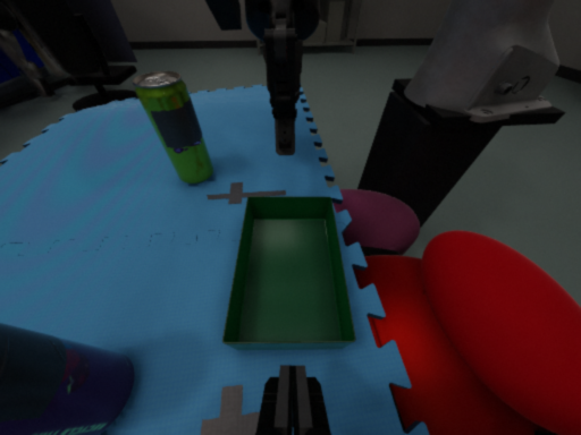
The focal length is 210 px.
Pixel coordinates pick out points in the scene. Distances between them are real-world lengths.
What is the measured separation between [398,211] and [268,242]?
282 millimetres

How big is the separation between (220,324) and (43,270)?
8.98 inches

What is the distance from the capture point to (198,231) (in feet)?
0.928

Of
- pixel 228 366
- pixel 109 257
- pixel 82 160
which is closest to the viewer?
pixel 228 366

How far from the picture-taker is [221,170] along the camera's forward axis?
370mm

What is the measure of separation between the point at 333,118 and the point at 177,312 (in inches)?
59.16

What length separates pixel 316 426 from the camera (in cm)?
8.2

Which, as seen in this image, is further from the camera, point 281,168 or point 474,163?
point 474,163

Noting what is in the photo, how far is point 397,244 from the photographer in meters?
0.379

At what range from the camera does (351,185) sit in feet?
3.172

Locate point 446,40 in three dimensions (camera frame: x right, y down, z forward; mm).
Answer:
(224, -255, 299)

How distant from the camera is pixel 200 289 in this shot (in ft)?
0.760

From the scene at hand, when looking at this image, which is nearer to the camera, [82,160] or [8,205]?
[8,205]

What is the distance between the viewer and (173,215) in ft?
0.987

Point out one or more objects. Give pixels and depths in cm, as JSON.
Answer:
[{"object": "green can", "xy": [190, 159], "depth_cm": 30.6}, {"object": "green tray", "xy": [289, 233], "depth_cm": 27.9}]

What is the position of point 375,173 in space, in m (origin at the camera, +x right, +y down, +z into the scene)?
(0.207, -0.107, 0.509)

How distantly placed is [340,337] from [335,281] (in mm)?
53

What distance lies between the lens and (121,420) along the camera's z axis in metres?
0.164
